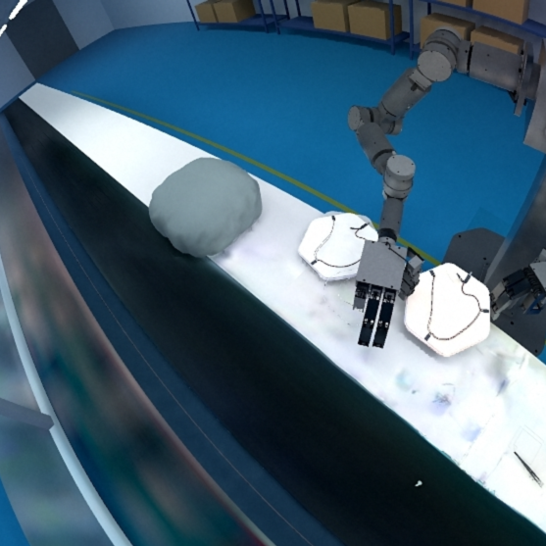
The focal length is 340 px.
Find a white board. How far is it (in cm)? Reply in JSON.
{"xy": [460, 306], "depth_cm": 68.6}
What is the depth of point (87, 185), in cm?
146.1
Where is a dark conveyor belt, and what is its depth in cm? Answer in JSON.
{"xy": [359, 500], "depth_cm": 59.1}
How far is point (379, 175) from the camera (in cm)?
199.3
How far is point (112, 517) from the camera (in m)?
0.67
